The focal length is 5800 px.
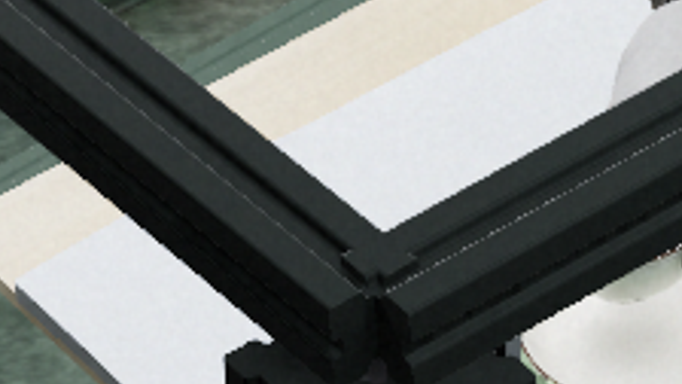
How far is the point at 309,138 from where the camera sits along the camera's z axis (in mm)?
4082

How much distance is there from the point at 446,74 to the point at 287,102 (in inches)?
4.57

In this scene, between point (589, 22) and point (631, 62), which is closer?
point (631, 62)

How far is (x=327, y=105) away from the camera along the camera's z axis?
4139 mm

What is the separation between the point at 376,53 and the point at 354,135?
0.11m

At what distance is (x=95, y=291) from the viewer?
3.98m

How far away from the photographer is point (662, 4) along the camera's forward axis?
3.51m

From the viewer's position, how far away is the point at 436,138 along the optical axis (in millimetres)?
4075

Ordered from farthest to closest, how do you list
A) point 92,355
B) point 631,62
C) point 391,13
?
point 391,13 > point 92,355 > point 631,62

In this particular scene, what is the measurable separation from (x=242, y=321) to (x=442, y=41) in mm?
337

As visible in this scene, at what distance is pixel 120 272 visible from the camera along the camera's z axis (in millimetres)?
3993

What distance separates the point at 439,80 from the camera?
13.516 ft

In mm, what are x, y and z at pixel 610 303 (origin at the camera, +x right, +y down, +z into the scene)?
(182, 75, 3924)

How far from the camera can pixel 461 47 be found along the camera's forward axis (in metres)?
4.14

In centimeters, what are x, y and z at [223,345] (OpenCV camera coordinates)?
(-7.9, 10.4, 393.4)

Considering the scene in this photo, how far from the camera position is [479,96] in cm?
410.5

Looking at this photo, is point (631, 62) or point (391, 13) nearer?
point (631, 62)

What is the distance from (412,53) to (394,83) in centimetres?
6.2

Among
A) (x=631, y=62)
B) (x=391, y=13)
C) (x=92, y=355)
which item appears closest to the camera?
(x=631, y=62)

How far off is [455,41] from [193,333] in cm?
36.3

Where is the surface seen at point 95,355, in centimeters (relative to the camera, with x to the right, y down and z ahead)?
(-16.6, 11.1, 393.9)

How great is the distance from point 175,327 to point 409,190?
0.671 ft
